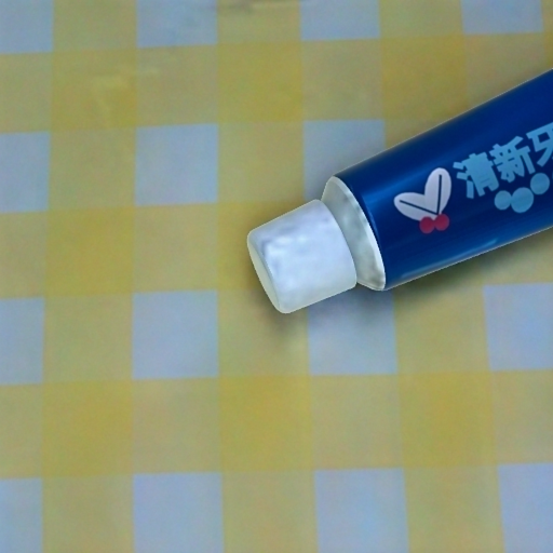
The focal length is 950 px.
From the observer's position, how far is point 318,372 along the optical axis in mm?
293

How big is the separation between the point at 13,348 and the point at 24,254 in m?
0.030

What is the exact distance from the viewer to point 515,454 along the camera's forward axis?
11.27 inches

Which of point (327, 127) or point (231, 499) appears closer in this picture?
point (231, 499)

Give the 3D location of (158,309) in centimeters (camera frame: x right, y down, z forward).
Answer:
(-3.7, 1.0, 29.8)

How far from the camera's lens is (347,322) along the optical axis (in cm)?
29.6

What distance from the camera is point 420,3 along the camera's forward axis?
1.047 feet

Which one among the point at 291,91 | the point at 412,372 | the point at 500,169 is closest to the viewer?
the point at 500,169

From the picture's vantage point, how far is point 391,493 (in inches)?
11.19

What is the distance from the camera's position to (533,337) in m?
0.294

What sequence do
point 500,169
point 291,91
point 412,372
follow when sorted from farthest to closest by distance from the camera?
point 291,91, point 412,372, point 500,169

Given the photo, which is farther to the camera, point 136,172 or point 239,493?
point 136,172

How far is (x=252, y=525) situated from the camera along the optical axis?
0.283 metres

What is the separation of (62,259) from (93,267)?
0.010 metres

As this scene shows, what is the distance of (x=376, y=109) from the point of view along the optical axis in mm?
311

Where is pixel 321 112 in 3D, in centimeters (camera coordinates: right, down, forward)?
(1.5, -5.4, 31.1)

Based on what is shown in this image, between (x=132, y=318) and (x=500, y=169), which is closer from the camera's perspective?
(x=500, y=169)

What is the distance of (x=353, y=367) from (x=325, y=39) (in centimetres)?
11.0

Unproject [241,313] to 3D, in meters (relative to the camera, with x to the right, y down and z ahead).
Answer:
(-0.011, 0.012, 0.297)

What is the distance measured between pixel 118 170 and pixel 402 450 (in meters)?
0.127

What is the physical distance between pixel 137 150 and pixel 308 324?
0.080 metres

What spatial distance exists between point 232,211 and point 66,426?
0.085 m

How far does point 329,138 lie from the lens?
1.015 feet
